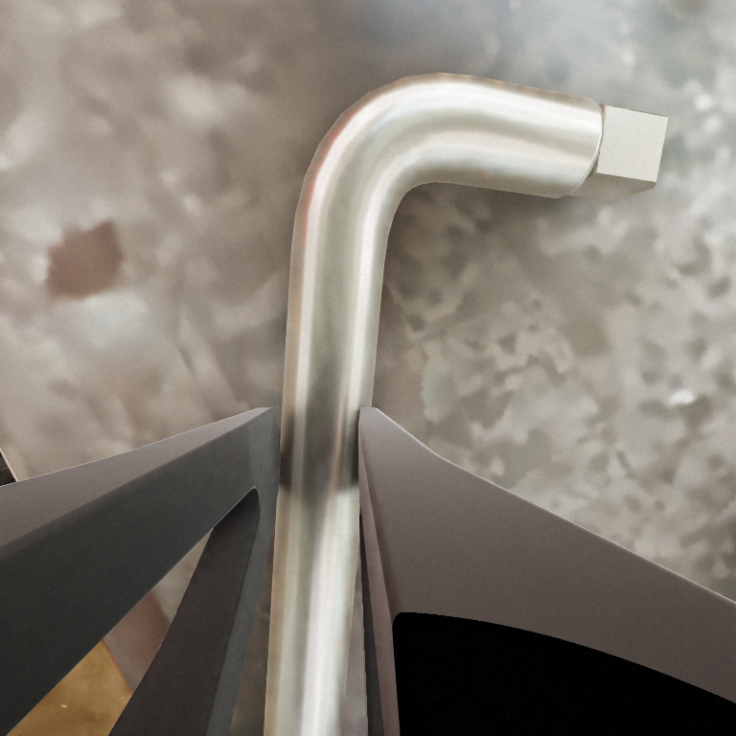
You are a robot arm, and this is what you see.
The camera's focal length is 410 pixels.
Operator: At what distance from the camera does the spot at pixel column 178, row 508 appear?
[1] 3.7 cm [2] 5.7 cm
Robot: [1] 3.7 cm
Operator: is the spot at pixel column 706, row 670 nearer to camera compared to the spot at pixel column 636, row 143
[1] Yes [2] No
Robot: [1] Yes
Operator: Check whether the distance from the camera to the spot at pixel column 302, row 222 is below 10 cm.
[1] No [2] Yes
Robot: [2] Yes
Operator: What is the distance between the spot at pixel column 302, row 222 and the spot at pixel column 529, row 187, measured point to point?
[1] 8.9 cm [2] 1.9 cm [3] 4.2 cm [4] 19.2 cm
Robot: [3] 4.2 cm
